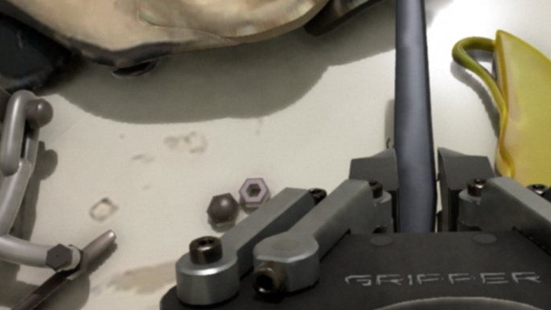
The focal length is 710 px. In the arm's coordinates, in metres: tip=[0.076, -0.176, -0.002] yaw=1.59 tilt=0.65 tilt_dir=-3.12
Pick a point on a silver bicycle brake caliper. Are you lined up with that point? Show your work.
Silver bicycle brake caliper: pixel (12, 123)
Where the gripper would land if lowered straight down: (411, 193)
Error right in the picture ≈ -0.144 m
Error up in the picture ≈ 0.021 m
Picture right, in the arm's axes = (cos(yaw), sin(yaw)) = (cos(1.59), sin(1.59)) = (-0.019, 1.000)
Picture up, in the arm's axes = (-sin(yaw), cos(yaw)) = (-1.000, -0.019)
Move = error right × picture right + error up × picture up = -0.144 × (-0.019, 1.000) + 0.021 × (-1.000, -0.019) = (-0.018, -0.144) m
New position = tip + move = (0.076, -0.176) + (-0.018, -0.144) = (0.058, -0.320) m
Distance to move = √((-0.018)² + (-0.144)²) = 0.145 m
Lined up (within 0.02 m)? 0.145 ≥ 0.02, so no
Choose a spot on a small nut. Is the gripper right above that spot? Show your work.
Small nut: pixel (257, 184)
Where the gripper would land if lowered straight down: (411, 193)
Error right in the picture ≈ -0.058 m
Error up in the picture ≈ 0.003 m
Picture right, in the arm's axes = (cos(yaw), sin(yaw)) = (cos(1.59), sin(1.59)) = (-0.019, 1.000)
Picture up, in the arm's axes = (-sin(yaw), cos(yaw)) = (-1.000, -0.019)
Move = error right × picture right + error up × picture up = -0.058 × (-0.019, 1.000) + 0.003 × (-1.000, -0.019) = (-0.002, -0.058) m
New position = tip + move = (0.076, -0.176) + (-0.002, -0.058) = (0.074, -0.234) m
Distance to move = √((-0.002)² + (-0.058)²) = 0.058 m
Lined up (within 0.02 m)? 0.058 ≥ 0.02, so no
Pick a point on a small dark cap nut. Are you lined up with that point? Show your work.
Small dark cap nut: pixel (220, 213)
Where the gripper would land if lowered straight down: (411, 193)
Error right in the picture ≈ -0.070 m
Error up in the picture ≈ -0.009 m
Picture right, in the arm's axes = (cos(yaw), sin(yaw)) = (cos(1.59), sin(1.59)) = (-0.019, 1.000)
Picture up, in the arm's axes = (-sin(yaw), cos(yaw)) = (-1.000, -0.019)
Move = error right × picture right + error up × picture up = -0.070 × (-0.019, 1.000) + (-0.009) × (-1.000, -0.019) = (0.010, -0.070) m
New position = tip + move = (0.076, -0.176) + (0.010, -0.070) = (0.086, -0.246) m
Distance to move = √(0.010² + (-0.070)²) = 0.071 m
Lined up (within 0.02 m)? 0.071 ≥ 0.02, so no
